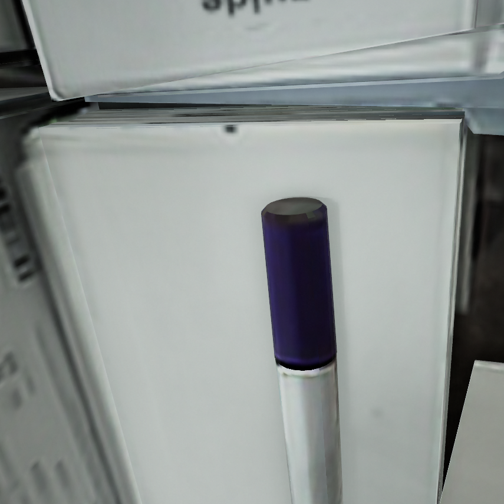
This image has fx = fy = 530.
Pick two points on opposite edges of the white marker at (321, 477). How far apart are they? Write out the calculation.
Real span ≈ 1.2 cm
Opposite edges: (288, 479), (341, 476)
Span in pixels = sqrt((341 - 288)^2 + (479 - 476)^2) = 53 px
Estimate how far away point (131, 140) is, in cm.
10.6
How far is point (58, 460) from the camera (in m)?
0.12
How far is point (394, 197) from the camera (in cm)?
9.6
